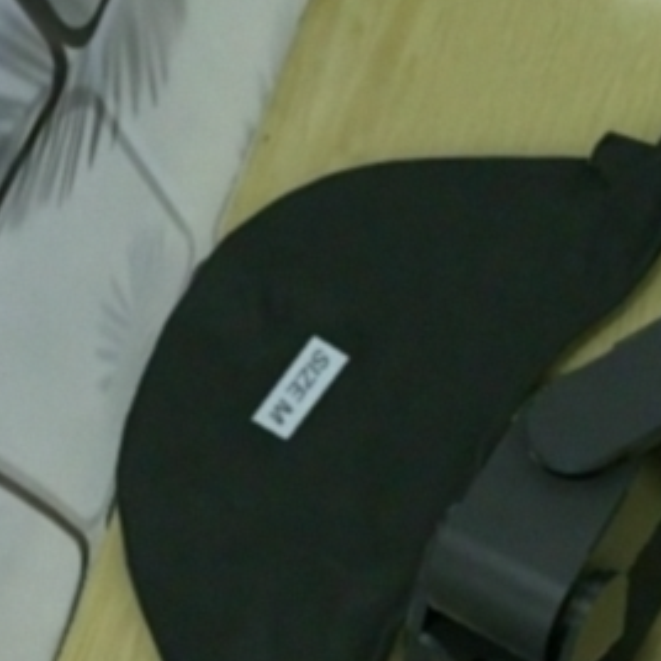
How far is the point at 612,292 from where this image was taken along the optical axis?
0.734 m

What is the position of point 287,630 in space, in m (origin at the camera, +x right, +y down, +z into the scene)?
(-0.023, 0.161, 0.717)

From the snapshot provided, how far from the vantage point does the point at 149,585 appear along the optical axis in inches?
29.64

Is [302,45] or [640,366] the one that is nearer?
[640,366]

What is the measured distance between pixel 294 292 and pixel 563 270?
159 millimetres

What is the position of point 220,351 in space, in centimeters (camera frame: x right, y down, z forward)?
(-6.4, 1.3, 80.0)

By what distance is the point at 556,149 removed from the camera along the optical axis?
80.7cm

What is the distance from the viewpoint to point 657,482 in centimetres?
53.7

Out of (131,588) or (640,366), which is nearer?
(640,366)

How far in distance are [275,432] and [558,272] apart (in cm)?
18.3

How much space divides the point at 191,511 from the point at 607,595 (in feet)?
1.021

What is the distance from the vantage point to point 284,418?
770mm

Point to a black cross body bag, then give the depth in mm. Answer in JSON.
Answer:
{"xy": [432, 346], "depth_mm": 755}

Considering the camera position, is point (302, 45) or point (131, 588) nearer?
point (131, 588)

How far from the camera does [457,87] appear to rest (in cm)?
85.5

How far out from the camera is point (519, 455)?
1.754 ft

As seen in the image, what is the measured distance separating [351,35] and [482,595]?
0.491 metres

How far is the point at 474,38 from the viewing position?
0.868 m
